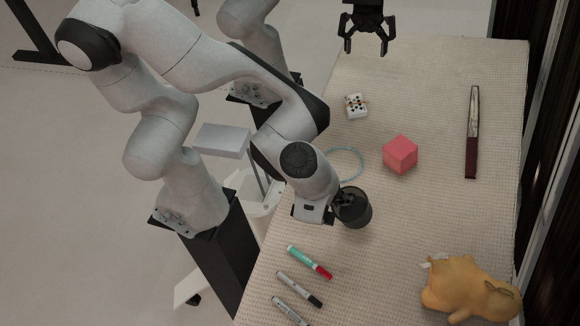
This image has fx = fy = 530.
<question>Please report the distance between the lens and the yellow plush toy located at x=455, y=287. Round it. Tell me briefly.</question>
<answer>Maybe 1.1 m.</answer>
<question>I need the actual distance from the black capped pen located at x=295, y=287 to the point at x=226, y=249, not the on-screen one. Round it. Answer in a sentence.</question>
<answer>I'd say 0.3 m.</answer>
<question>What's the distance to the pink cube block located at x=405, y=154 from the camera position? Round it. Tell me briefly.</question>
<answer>Depth: 1.4 m.</answer>
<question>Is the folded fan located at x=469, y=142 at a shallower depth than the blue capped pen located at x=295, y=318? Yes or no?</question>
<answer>no</answer>
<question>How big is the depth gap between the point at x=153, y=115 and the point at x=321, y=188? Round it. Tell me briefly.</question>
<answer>Around 0.2 m deeper.</answer>
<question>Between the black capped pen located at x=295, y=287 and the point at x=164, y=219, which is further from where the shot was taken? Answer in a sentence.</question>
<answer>That would be the point at x=164, y=219.</answer>
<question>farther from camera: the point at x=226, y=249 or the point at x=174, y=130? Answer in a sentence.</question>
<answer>The point at x=226, y=249 is further away.</answer>
